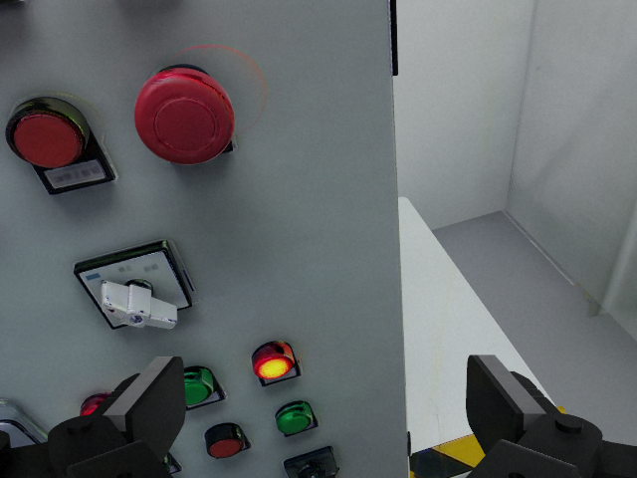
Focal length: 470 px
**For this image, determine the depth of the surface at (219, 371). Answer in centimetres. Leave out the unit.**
35.5

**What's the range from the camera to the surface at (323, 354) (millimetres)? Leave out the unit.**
375

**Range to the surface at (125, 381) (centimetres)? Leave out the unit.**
13.2

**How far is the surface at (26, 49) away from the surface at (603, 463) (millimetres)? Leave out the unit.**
240

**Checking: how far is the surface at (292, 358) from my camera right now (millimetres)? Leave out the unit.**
347

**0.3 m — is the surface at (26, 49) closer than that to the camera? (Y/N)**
Y.

